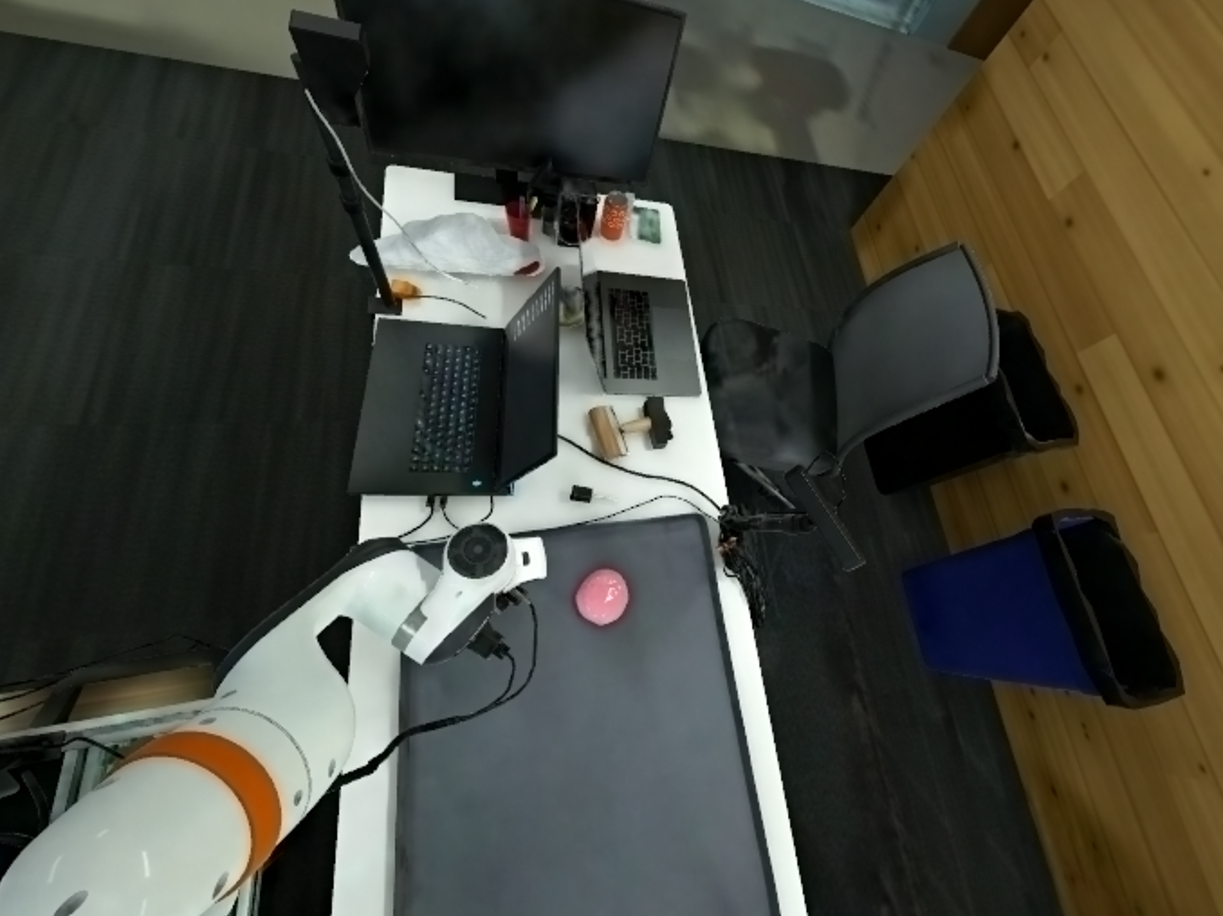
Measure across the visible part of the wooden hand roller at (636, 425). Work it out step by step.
True size ~ 18.0 cm
Opposite edges: (595, 435), (668, 418)
Size in the image = sqrt((668 - 595)**2 + (435 - 418)**2) = 75 px
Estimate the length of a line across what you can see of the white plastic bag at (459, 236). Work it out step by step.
True size ~ 13.1 cm
Opposite edges: (457, 271), (461, 212)
Size in the image = sqrt((461 - 457)**2 + (271 - 212)**2) = 59 px
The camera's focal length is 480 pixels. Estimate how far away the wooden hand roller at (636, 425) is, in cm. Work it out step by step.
Depth = focal length * true size / size in the image = 480 * 18.0 / 75 = 115.2 cm
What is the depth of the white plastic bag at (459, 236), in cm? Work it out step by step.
Depth = focal length * true size / size in the image = 480 * 13.1 / 59 = 106.6 cm
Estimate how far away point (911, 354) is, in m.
1.298
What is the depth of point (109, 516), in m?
1.390
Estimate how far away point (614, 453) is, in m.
1.076
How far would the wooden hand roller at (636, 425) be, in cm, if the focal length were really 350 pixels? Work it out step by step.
Depth = focal length * true size / size in the image = 350 * 18.0 / 75 = 84.0 cm
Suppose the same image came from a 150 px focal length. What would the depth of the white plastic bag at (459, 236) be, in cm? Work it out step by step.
Depth = focal length * true size / size in the image = 150 * 13.1 / 59 = 33.3 cm
